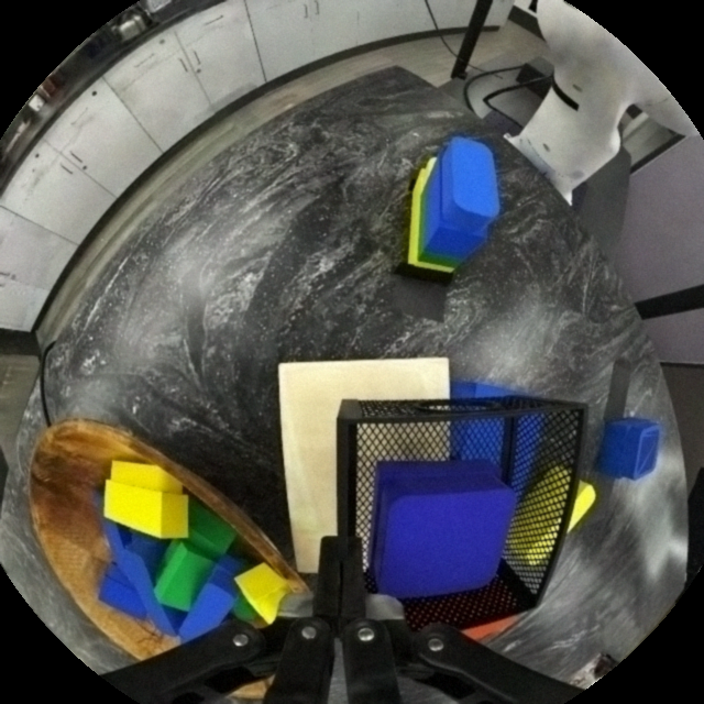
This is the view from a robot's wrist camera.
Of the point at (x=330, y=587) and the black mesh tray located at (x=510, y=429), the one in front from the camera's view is the point at (x=330, y=587).
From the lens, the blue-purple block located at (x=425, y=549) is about 9.8 cm away.
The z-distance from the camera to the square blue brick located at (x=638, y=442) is 18.1 cm.
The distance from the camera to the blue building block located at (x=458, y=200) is 12.8 cm.
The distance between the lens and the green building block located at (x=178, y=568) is 15.3 cm.
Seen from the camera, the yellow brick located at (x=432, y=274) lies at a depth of 22.2 cm.
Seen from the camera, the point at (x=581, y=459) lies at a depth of 8.3 cm.
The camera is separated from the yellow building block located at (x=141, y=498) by 16.3 cm.
